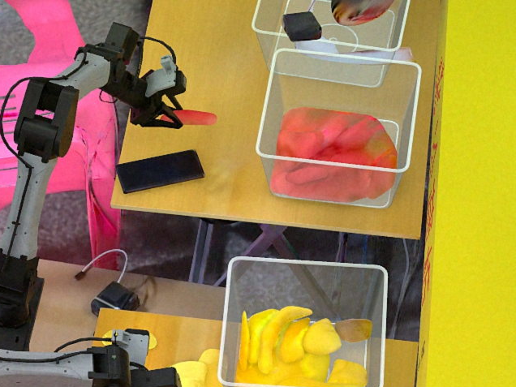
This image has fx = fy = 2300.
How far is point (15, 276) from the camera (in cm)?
417.0
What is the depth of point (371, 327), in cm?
427.2
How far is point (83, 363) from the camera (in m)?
3.660
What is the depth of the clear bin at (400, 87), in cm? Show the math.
Real size ≈ 29.4 cm
Edge pixels: (261, 119), (412, 137)
Apparent size = √((412 - 261)² + (137 - 119)²) = 152 px
Depth = focal length × real size / apparent size = 2300 × 29.4 / 152 = 444.9 cm
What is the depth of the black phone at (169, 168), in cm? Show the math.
Real size ≈ 16.3 cm
Edge pixels: (119, 179), (200, 162)
Apparent size = √((200 - 119)² + (179 - 162)²) = 83 px
Depth = focal length × real size / apparent size = 2300 × 16.3 / 83 = 451.7 cm
